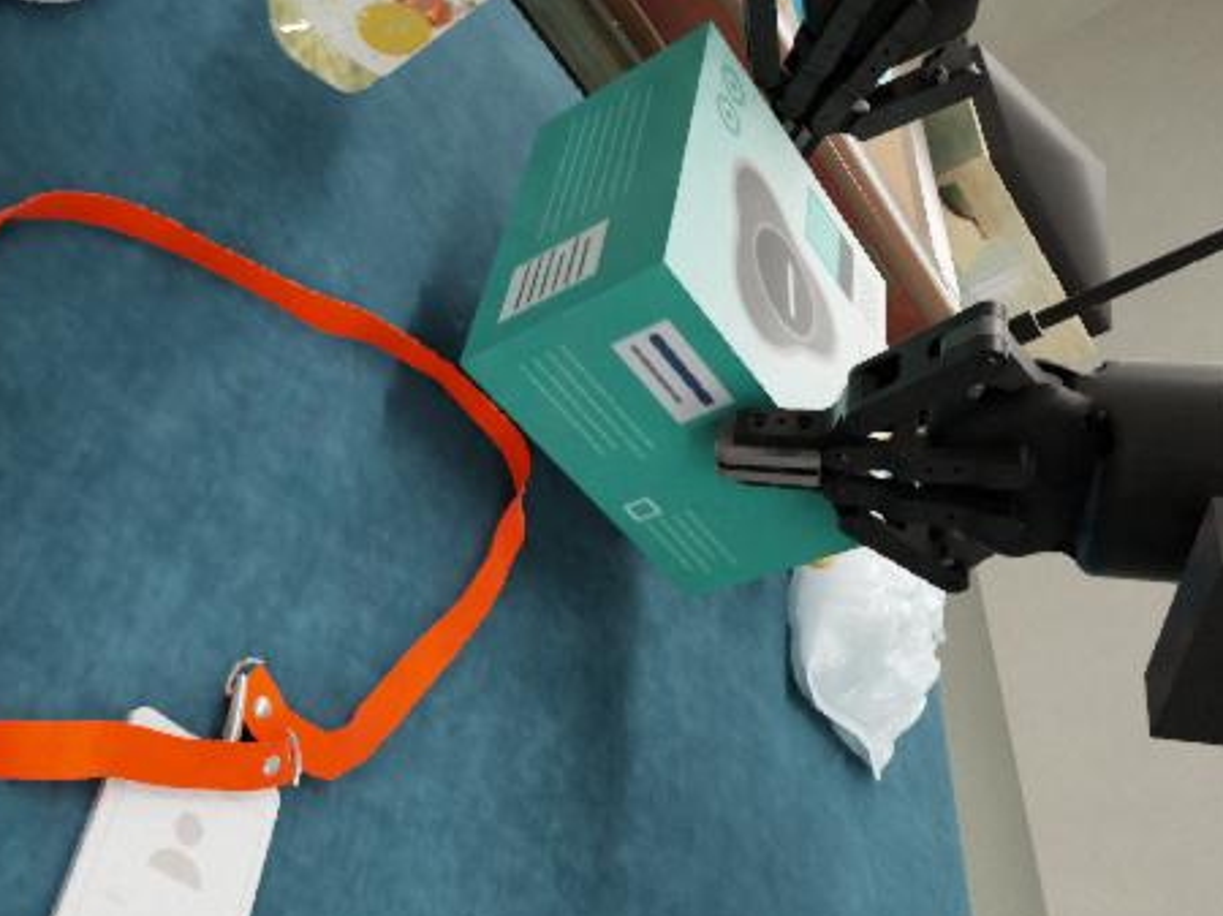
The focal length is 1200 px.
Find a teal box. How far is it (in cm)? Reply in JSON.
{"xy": [623, 305], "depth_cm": 42.1}
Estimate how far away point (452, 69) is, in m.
0.66
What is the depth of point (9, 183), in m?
0.38
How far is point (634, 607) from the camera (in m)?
0.60
